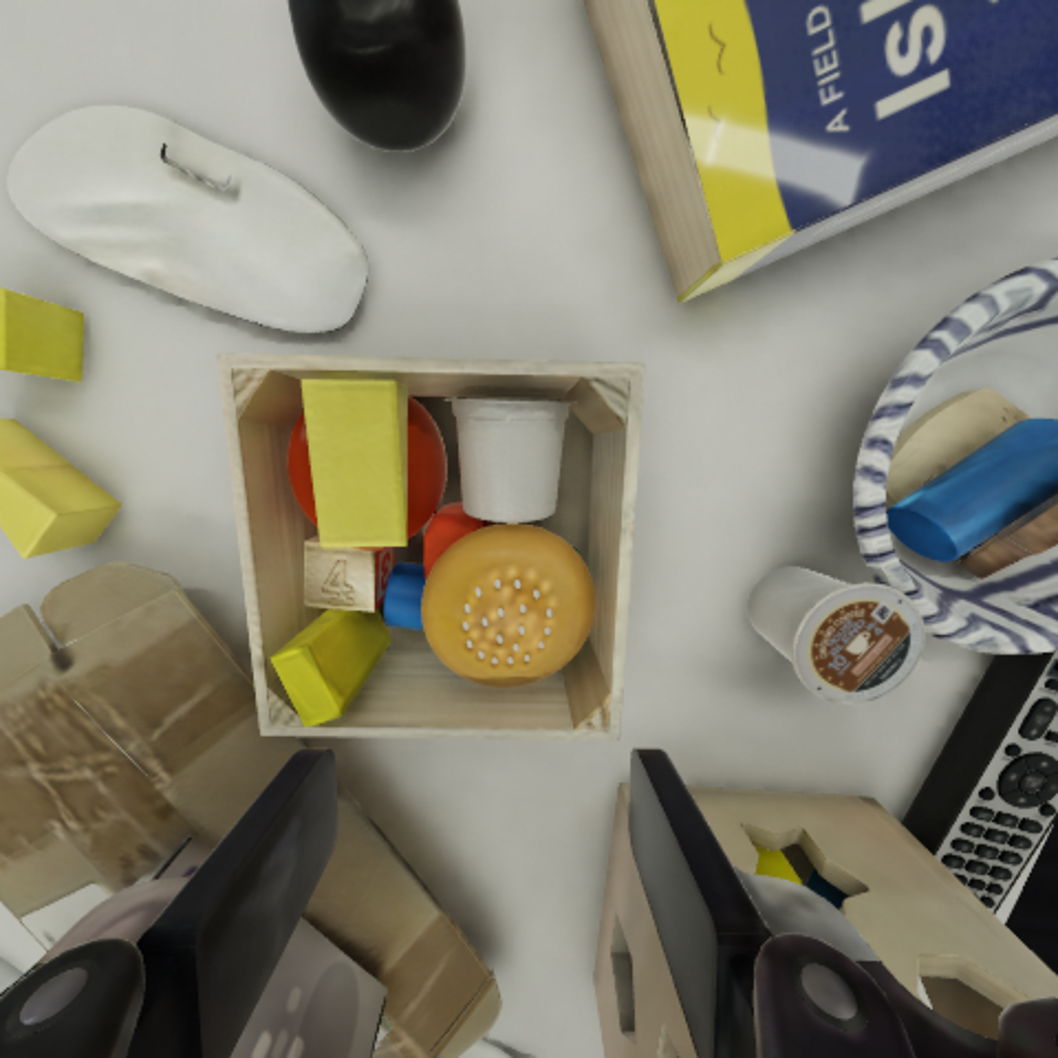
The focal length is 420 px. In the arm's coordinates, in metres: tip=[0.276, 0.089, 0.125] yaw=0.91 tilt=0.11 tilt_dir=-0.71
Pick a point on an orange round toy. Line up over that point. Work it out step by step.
Orange round toy: at (527, 583)
Where the gripper would land: (496, 636)
Gap right in the image ≈ 0.012 m
Gap up in the image ≈ 0.021 m
Image right, in the arm's axes = (cos(yaw), sin(yaw)) = (cos(0.91), sin(0.91)) = (0.614, 0.790)
Image up, in the arm's axes = (-sin(yaw), cos(yaw)) = (-0.790, 0.614)
Move = gap right × image right + gap up × image up = 0.012 × (0.614, 0.790) + 0.021 × (-0.790, 0.614) = (-0.009, 0.022) m
New position = tip + move = (0.276, 0.089) + (-0.009, 0.022) = (0.267, 0.111) m
Length of the move = √((-0.009)² + 0.022²) = 0.024 m
Lined up before moving (within 0.02 m)? 0.024 ≥ 0.02, so no
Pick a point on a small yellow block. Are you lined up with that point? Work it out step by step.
Small yellow block: at (311, 660)
Where the gripper would land: (496, 636)
Gap right in the image ≈ -0.064 m
Gap up in the image ≈ -0.003 m
Image right, in the arm's axes = (cos(yaw), sin(yaw)) = (cos(0.91), sin(0.91)) = (0.614, 0.790)
Image up, in the arm's axes = (-sin(yaw), cos(yaw)) = (-0.790, 0.614)
Move = gap right × image right + gap up × image up = -0.064 × (0.614, 0.790) + (-0.003) × (-0.790, 0.614) = (-0.037, -0.052) m
New position = tip + move = (0.276, 0.089) + (-0.037, -0.052) = (0.239, 0.037) m
Length of the move = √((-0.037)² + (-0.052)²) = 0.064 m
Lined up (within 0.02 m)? 0.064 ≥ 0.02, so no
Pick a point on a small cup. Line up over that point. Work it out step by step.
Small cup: at (812, 607)
Where the gripper would land: (496, 636)
Gap right in the image ≈ 0.121 m
Gap up in the image ≈ 0.009 m
Image right, in the arm's axes = (cos(yaw), sin(yaw)) = (cos(0.91), sin(0.91)) = (0.614, 0.790)
Image up, in the arm's axes = (-sin(yaw), cos(yaw)) = (-0.790, 0.614)
Move = gap right × image right + gap up × image up = 0.121 × (0.614, 0.790) + 0.009 × (-0.790, 0.614) = (0.067, 0.101) m
New position = tip + move = (0.276, 0.089) + (0.067, 0.101) = (0.343, 0.190) m
Length of the move = √(0.067² + 0.101²) = 0.121 m
Lined up before moving (within 0.02 m)? 0.121 ≥ 0.02, so no
